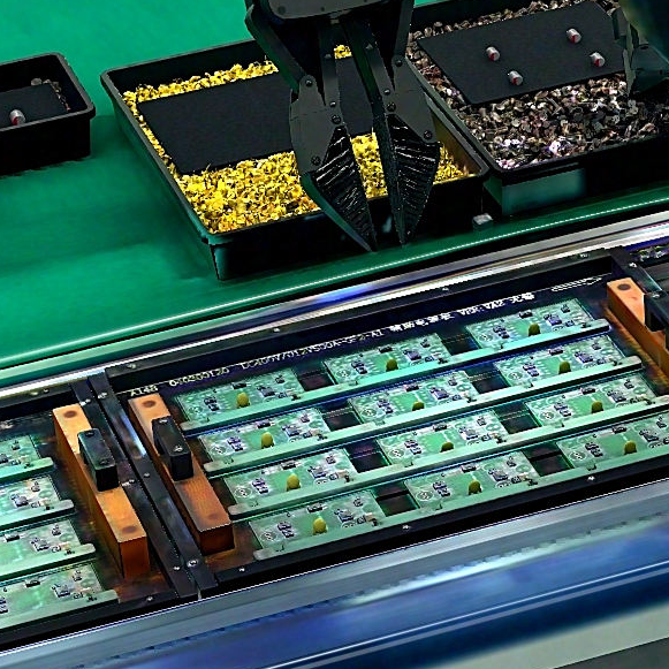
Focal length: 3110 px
Less than 0.8 metres from the camera: is that where the black carrier at pixel (145,415) is? Return a boolean.
Answer:
False
Report the depth value at the spot at pixel (379,477). Answer in metres. Number only.
Answer:
1.62
What is the depth value of the spot at pixel (514,601) (metres)? Number only.
Answer:
1.53
What's the as-the-crow-flies distance from the black carrier at pixel (145,415) to the spot at pixel (196,651) (metres)? Number only.
Answer:
0.20
What distance separates the spot at pixel (196,651) from the camera (metres)? Number only.
Answer:
1.51
Do you think the spot at pixel (120,107) or the spot at pixel (305,598) is closer to the camera?
Answer:
spot at pixel (305,598)
How far away from the viewer does the spot at pixel (223,198) sit (metres)? Number only.
Answer:
1.86
Quick one: depth of the spot at pixel (1,93) (metres)? Number only.
Answer:
2.01
